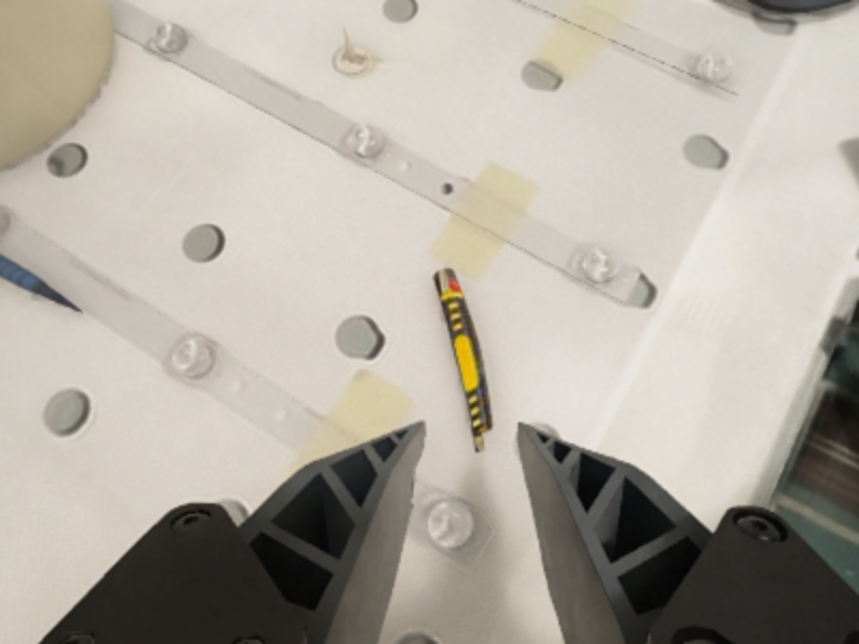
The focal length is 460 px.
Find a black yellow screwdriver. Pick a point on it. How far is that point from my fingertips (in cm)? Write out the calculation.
Where the fingertips would meet: at (471, 431), depth: about 12.0 cm
Black yellow screwdriver: at (482, 416), depth: about 15.8 cm
Ahead = object depth - fingertip depth = 15.8 - 12.0 = 3.8 cm
Right of the fingertips: about 0.4 cm
Down from the fingertips: about 0.2 cm
Straight-line distance = sqrt(ahead^2 + right^2 + down^2) = sqrt(3.8^2 + 0.4^2 + 0.2^2) = 3.8 cm
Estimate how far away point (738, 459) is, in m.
0.147
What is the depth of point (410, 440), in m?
0.099
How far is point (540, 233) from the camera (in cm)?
18.5
